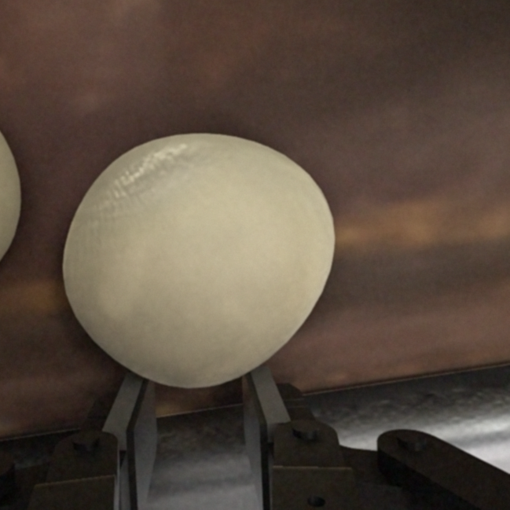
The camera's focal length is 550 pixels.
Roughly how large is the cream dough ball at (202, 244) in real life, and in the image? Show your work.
Actual size ≈ 6.2 cm
Edges: (131, 370), (260, 143)
Size in the image = √((260 − 131)² + (370 − 143)²) = 261 px
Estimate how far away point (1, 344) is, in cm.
15.5
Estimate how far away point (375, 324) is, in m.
0.158
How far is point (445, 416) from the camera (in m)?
0.159
